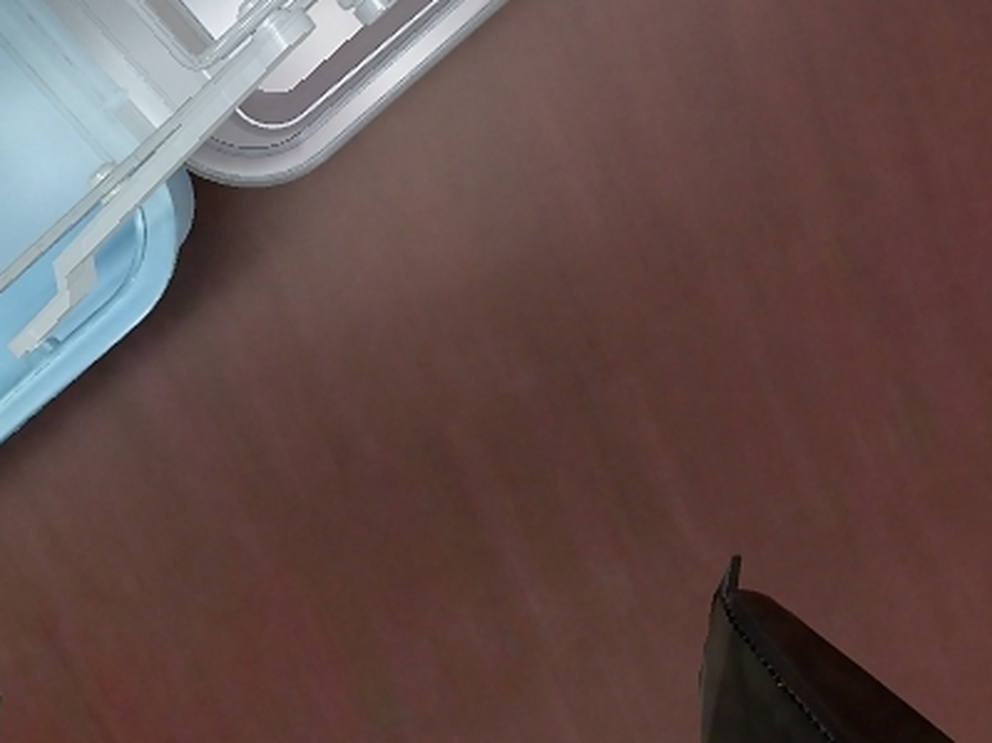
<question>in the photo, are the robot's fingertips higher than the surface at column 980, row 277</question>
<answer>No.</answer>
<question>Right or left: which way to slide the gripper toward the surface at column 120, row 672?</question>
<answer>Hmm, left.</answer>
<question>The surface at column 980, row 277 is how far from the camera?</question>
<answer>Close to 285 millimetres.</answer>
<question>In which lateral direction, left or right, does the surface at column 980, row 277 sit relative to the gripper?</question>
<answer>Right, no doubt.</answer>
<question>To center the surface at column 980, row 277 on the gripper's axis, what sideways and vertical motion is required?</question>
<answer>It's 148 millimetres right and 56 millimetres down in the gripper's frame.</answer>
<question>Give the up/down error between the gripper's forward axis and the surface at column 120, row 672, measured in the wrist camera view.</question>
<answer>The surface at column 120, row 672 is 160 millimetres down.</answer>
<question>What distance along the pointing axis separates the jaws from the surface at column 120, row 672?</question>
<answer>Approx. 152 millimetres.</answer>
